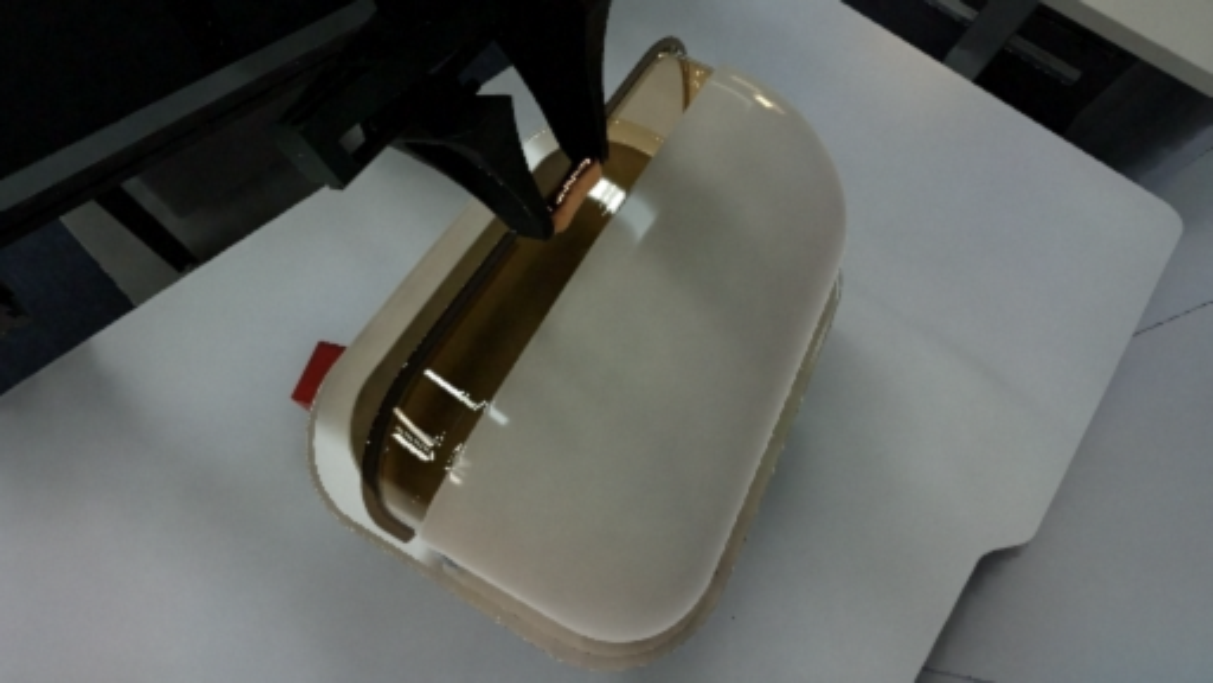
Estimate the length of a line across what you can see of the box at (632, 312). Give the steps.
Physical span ≈ 31.5 cm
Opposite edges: (455, 595), (773, 88)
Span in pixels = √((773 − 455)² + (595 − 88)²) = 598 px
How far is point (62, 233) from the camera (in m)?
1.306
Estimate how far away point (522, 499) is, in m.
0.200
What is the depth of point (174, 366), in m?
0.456
